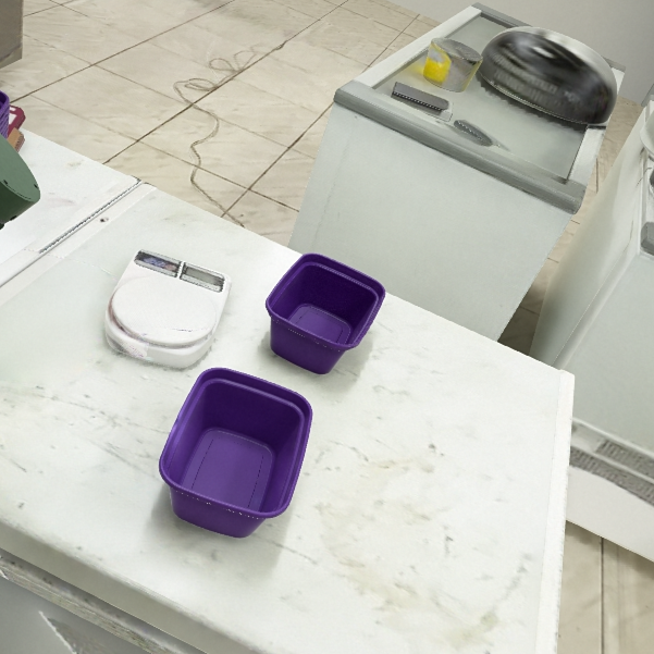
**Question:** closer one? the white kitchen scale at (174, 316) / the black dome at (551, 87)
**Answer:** the white kitchen scale

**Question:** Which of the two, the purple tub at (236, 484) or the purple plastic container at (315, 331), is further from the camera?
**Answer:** the purple plastic container

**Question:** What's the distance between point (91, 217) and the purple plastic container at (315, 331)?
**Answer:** roughly 35.4cm

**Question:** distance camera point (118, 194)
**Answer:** roughly 106.0cm

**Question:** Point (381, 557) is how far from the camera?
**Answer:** roughly 71.1cm

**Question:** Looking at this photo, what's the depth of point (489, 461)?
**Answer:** roughly 86.4cm

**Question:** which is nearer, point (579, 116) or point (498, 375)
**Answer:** point (498, 375)

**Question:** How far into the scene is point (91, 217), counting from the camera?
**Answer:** roughly 100.1cm

